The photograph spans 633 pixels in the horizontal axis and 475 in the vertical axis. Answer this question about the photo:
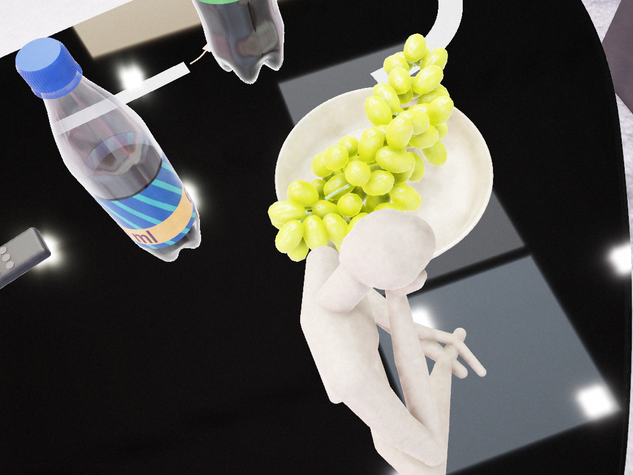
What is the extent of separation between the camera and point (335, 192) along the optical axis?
445 mm

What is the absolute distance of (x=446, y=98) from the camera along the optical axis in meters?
0.43

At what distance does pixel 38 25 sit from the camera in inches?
50.36

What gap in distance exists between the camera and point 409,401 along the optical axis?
29.6 cm

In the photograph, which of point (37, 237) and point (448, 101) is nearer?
point (448, 101)

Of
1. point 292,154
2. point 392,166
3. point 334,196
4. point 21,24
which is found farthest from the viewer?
point 21,24

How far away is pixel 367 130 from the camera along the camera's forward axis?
41.6cm

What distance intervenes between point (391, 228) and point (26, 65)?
233 mm

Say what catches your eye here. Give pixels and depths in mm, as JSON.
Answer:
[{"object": "beige figure sculpture", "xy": [342, 336], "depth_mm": 271}, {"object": "bottle", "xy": [163, 225], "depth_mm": 439}]

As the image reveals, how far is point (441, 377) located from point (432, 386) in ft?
0.04

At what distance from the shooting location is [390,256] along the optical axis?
0.775ft

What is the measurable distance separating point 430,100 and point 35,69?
310 millimetres

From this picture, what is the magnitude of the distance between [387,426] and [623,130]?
0.90 m

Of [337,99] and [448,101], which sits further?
[337,99]

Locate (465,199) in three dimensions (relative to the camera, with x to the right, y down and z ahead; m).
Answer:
(0.138, -0.035, 0.491)

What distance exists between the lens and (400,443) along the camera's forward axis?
0.918 feet

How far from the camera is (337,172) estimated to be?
470 mm

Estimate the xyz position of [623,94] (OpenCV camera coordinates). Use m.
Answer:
(0.565, -0.263, 0.972)
